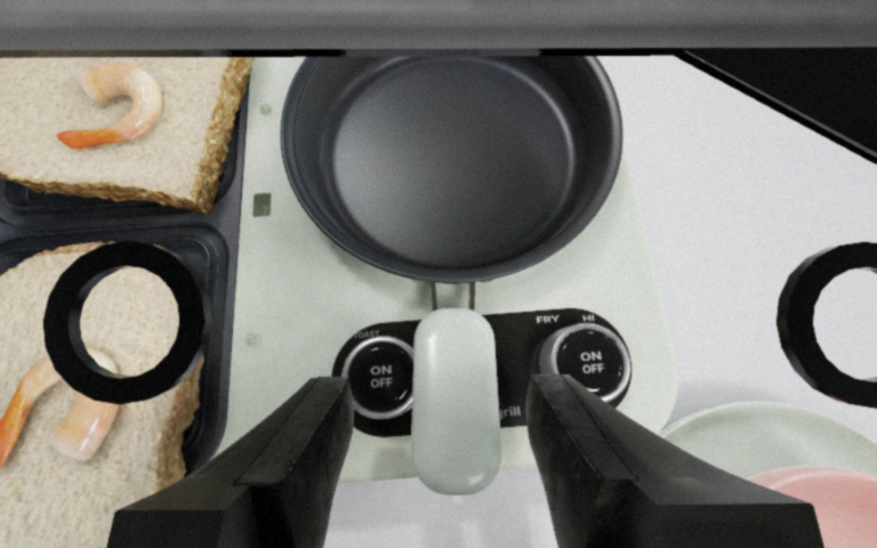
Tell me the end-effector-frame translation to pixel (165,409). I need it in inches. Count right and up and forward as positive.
(-4.3, -0.7, 0.9)
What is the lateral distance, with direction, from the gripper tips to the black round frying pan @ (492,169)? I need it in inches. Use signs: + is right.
1.2
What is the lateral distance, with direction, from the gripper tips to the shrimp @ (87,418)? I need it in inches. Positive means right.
-5.2
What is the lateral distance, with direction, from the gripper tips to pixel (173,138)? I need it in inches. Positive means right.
-5.1
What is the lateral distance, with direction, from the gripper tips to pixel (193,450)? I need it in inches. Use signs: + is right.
-4.2
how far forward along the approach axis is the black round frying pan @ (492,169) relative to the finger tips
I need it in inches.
4.3
